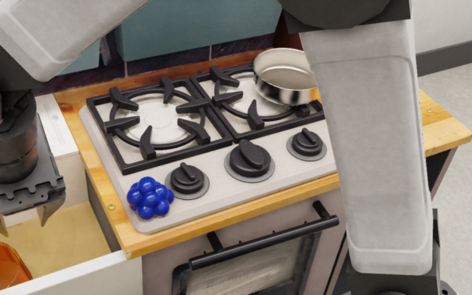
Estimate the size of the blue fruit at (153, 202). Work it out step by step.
True size ~ 4.9 cm
Endpoints: (130, 188), (168, 211)
Size in the image = sqrt((168 - 130)**2 + (211 - 188)**2) = 44 px
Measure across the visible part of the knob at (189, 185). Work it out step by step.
True size ~ 4.6 cm
Endpoints: (175, 168), (200, 197)
Size in the image = sqrt((200 - 175)**2 + (197 - 168)**2) = 38 px
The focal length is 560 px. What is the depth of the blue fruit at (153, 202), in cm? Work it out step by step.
Depth = focal length * true size / size in the image = 560 * 4.9 / 44 = 62.4 cm
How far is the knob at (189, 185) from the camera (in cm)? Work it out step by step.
Depth = focal length * true size / size in the image = 560 * 4.6 / 38 = 67.8 cm
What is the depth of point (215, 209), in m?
0.634
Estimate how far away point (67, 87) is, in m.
0.777
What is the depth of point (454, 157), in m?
1.639
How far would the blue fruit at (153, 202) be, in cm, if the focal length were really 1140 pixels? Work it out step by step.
Depth = focal length * true size / size in the image = 1140 * 4.9 / 44 = 127.0 cm
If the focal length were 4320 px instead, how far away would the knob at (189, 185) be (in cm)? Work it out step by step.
Depth = focal length * true size / size in the image = 4320 * 4.6 / 38 = 522.9 cm
